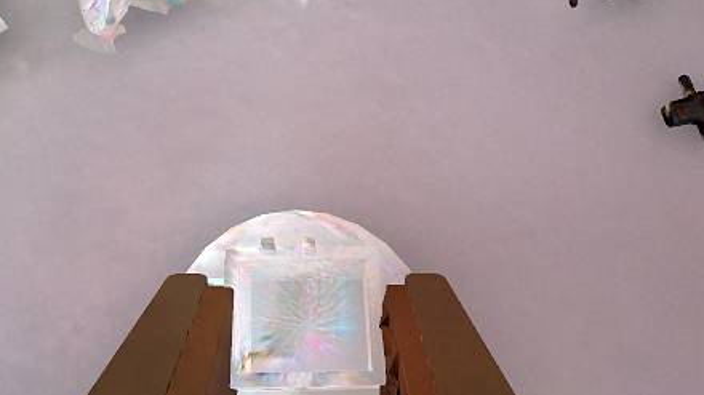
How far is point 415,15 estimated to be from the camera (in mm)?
108

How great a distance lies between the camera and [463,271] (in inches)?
3.69

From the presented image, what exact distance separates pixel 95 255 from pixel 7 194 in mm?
18

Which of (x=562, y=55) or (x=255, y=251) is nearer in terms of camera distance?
(x=255, y=251)

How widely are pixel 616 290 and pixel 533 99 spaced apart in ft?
0.111

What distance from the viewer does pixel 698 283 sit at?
0.095 metres

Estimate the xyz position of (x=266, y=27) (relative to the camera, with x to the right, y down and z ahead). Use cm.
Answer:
(-1.5, -3.0, 10.6)

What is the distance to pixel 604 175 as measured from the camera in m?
0.100

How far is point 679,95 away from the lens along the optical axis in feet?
0.345

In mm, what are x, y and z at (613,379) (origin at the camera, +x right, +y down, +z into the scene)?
(39, 27, 90)

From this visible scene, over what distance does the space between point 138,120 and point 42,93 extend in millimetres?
18

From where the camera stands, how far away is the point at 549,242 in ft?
0.315

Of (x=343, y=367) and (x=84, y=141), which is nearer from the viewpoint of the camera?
(x=343, y=367)

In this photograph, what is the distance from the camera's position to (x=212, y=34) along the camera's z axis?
0.105 m

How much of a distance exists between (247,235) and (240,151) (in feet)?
0.085

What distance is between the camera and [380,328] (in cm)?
6.1

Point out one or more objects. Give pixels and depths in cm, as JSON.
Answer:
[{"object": "black cross", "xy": [685, 114], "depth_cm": 10.0}]
